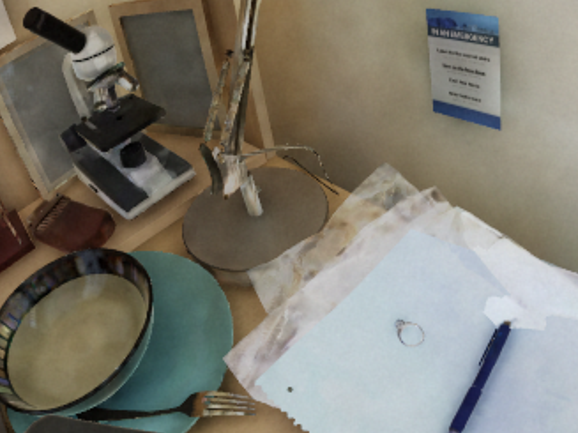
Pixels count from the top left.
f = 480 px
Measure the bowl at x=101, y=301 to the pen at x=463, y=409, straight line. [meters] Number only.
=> 0.381
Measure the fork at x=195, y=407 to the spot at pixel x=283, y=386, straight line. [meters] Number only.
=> 0.081
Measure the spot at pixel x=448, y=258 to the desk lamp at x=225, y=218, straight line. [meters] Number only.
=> 0.259
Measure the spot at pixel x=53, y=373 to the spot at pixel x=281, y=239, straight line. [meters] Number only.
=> 0.282
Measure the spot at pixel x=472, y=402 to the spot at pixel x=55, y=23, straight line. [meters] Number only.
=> 0.529
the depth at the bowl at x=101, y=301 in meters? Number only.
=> 0.500
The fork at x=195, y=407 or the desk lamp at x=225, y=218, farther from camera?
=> desk lamp
